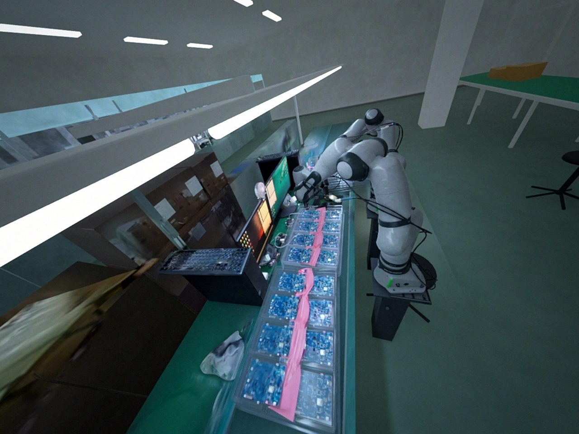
which farther the black keyboard @ (210, 261) or the monitor @ (277, 195)	the monitor
sensor-to-spot at (388, 265) distance	78.0 centimetres
depth at the clear board tray @ (301, 245)	112.7 centimetres
